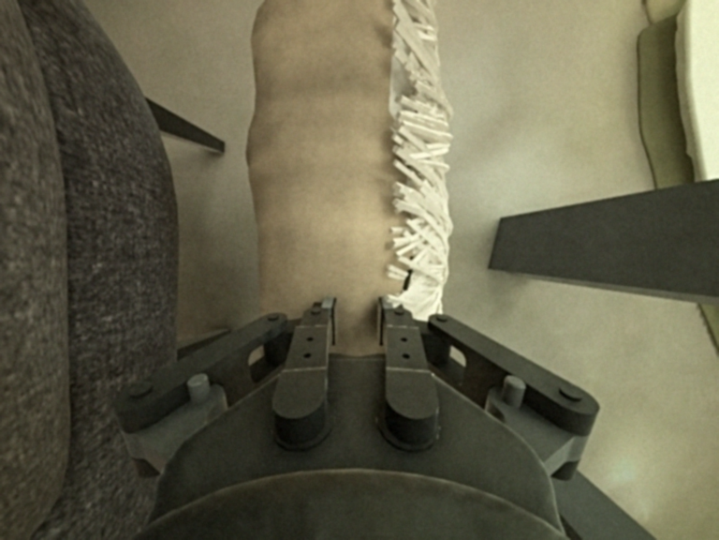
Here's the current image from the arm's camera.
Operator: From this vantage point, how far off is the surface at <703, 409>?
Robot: about 79.7 centimeters
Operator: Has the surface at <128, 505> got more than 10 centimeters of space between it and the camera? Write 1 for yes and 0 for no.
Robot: 1
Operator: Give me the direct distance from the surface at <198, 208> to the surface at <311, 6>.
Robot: about 52.1 centimeters
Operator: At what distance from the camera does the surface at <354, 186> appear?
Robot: about 12.1 centimeters
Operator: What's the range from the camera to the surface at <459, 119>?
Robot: about 59.3 centimeters
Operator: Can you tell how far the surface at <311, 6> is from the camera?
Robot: about 12.6 centimeters
